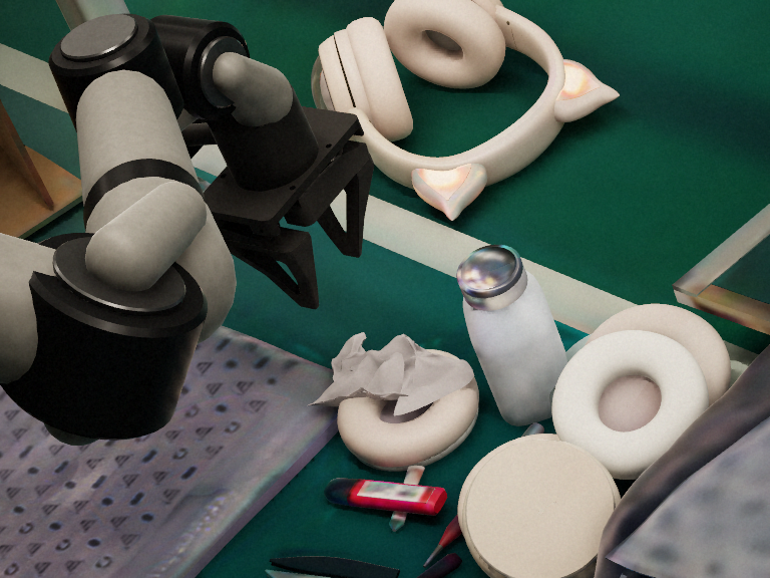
[request] Edge to edge, how wide is the red glue tube located at (385, 499)? Roughly is fine.
[reply] Maybe 2cm.
[request] Tell me: the white bottle located at (524, 328) or the white cat ear headphones located at (434, 56), which is nearer the camera?
[reply] That's the white bottle.
[request] camera to the crumpled white sheet located at (415, 365) distance pls
Roughly is fine.
[reply] I'd say 158cm.
[request] How far is the crumpled white sheet located at (415, 365) away from the white bottle located at (524, 328)? Roughly is fine.
[reply] ~11cm
